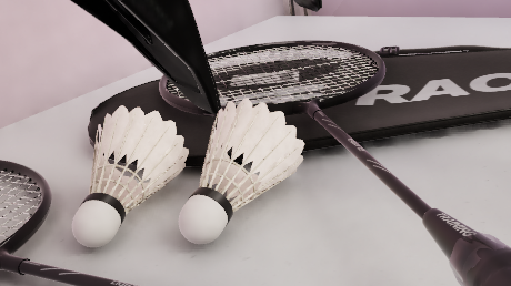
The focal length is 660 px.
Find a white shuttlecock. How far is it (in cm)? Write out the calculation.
Pixel: (281, 145)
Edges: (188, 198), (284, 118)
Size in pixels = sqrt((284 - 188)^2 + (198 - 118)^2) = 125 px
True size: about 7.5 cm
Depth = focal length * true size / size in pixels = 660 * 7.5 / 125 = 39.6 cm
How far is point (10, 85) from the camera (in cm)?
64.9
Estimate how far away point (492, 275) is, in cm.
23.0
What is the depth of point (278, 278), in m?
0.331
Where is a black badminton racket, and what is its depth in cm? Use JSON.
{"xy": [489, 262], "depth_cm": 23.6}
